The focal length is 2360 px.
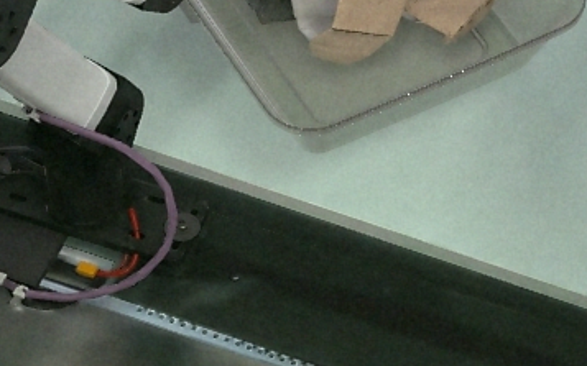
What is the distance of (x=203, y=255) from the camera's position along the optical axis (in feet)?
6.513

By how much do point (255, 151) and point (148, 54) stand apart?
150mm

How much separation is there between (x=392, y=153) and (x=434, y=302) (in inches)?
6.43

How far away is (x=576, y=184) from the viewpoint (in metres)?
2.030

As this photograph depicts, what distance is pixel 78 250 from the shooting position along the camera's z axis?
1.992 meters

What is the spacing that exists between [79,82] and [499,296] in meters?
0.405

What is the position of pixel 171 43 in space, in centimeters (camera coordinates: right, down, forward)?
(-11.0, -12.7, 213.5)

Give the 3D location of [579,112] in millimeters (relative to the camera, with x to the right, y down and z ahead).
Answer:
(251, -62, 2080)

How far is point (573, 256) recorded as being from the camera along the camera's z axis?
1.982 metres

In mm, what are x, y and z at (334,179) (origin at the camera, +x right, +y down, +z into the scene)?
(35, -3, 2036)

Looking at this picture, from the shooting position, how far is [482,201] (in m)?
2.020

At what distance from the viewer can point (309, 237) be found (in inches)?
79.55

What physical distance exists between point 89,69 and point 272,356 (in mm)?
281

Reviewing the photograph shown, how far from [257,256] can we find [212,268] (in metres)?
0.039

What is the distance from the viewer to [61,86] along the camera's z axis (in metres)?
1.820

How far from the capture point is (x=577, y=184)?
6.660ft

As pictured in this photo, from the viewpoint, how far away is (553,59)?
83.39 inches
